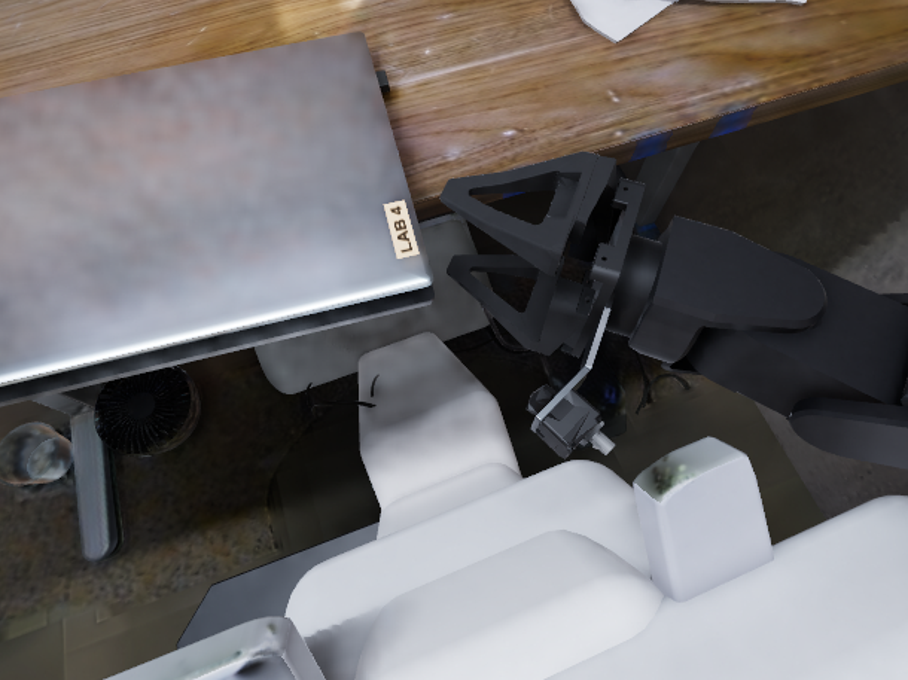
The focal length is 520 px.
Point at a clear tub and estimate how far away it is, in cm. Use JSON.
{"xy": [37, 450], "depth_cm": 115.0}
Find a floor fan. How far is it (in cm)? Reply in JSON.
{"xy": [130, 421], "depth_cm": 109.1}
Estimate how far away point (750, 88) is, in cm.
38.9
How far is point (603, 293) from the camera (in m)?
0.259
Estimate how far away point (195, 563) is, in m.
1.052
